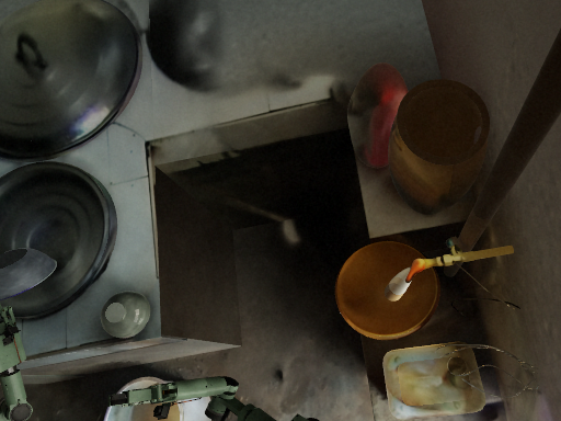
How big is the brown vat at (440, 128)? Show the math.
True size: about 37.7 cm
Opposite edges: (423, 214), (450, 80)
Apparent size = sqrt((450 - 423)^2 + (214 - 80)^2) = 137 px
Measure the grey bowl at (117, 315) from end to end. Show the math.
True size: about 13.4 cm
Opposite edges: (125, 291), (125, 337)
Apparent size = 337 - 291 = 46 px
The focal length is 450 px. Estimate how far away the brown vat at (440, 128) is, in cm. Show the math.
Distance = focal length * true size / apparent size = 450 * 37.7 / 137 = 123.8 cm
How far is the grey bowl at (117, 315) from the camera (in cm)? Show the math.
Distance = focal length * true size / apparent size = 450 * 13.4 / 46 = 131.1 cm
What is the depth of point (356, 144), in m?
1.397
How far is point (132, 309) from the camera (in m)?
1.304
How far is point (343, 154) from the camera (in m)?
1.633
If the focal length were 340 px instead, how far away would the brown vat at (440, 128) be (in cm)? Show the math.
Distance = focal length * true size / apparent size = 340 * 37.7 / 137 = 93.6 cm
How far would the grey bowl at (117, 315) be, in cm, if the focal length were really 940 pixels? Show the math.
Distance = focal length * true size / apparent size = 940 * 13.4 / 46 = 273.8 cm
